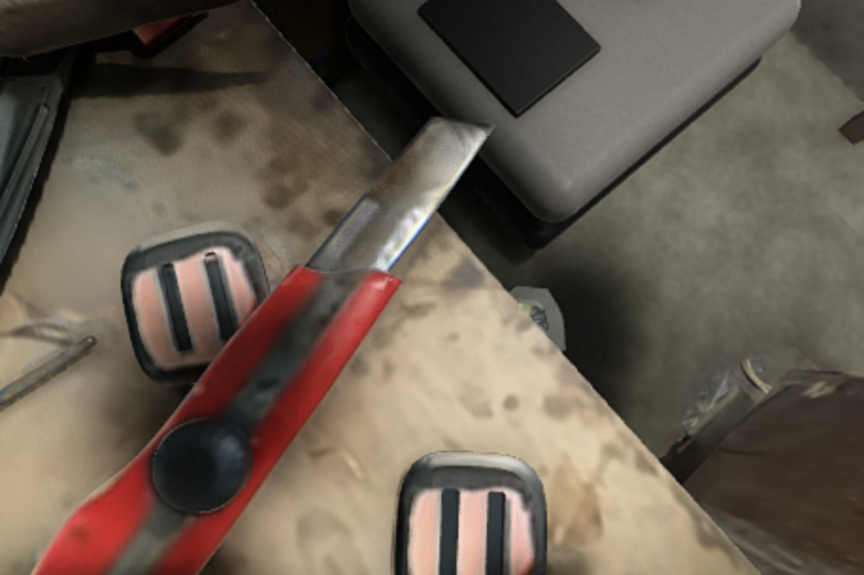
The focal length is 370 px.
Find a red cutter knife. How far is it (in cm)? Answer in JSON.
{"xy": [210, 436], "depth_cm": 8.7}
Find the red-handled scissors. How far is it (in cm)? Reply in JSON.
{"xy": [21, 121], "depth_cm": 10.8}
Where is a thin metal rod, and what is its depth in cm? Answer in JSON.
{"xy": [53, 364], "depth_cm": 10.6}
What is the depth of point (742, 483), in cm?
44.9
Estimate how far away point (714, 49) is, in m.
0.489
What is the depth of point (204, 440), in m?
0.087
